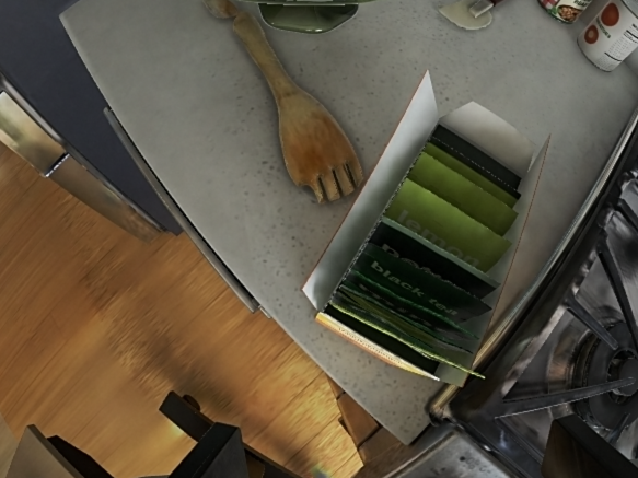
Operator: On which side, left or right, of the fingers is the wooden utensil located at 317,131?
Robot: I'm going with left.
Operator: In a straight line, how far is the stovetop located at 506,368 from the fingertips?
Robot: About 17.6 cm straight-line.
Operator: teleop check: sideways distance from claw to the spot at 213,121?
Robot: From here, 15.1 cm left.
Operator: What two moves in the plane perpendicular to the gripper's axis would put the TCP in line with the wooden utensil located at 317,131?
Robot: Shift 5.4 cm left and 14.9 cm up.
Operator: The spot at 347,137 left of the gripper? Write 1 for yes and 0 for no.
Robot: 1
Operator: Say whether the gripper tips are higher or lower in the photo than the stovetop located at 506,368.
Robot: The gripper tips are lower in the photo.
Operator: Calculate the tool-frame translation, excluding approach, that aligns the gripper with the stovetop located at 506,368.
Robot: Shift 9.2 cm right and 3.8 cm down.
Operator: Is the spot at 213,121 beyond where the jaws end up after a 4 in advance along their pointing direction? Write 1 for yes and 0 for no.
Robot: 1
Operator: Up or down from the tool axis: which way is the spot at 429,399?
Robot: Move down.
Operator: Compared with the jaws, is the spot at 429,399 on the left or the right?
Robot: Right!
